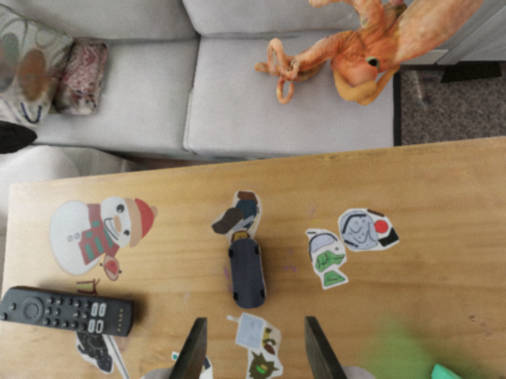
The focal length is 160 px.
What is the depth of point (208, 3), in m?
0.67
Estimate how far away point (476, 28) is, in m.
0.88
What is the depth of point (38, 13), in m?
0.76
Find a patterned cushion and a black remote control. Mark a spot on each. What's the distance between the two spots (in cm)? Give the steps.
Patterned cushion: pixel (90, 54), depth ≈ 77.5 cm
Black remote control: pixel (89, 320), depth ≈ 17.8 cm
Offset across the image ≈ 98.7 cm
Depth offset = 77.5 − 17.8 = 59.7 cm
Distance = √(offset across the image² + depth offset²) = √(98.7² + 59.7²) = 115.4 cm
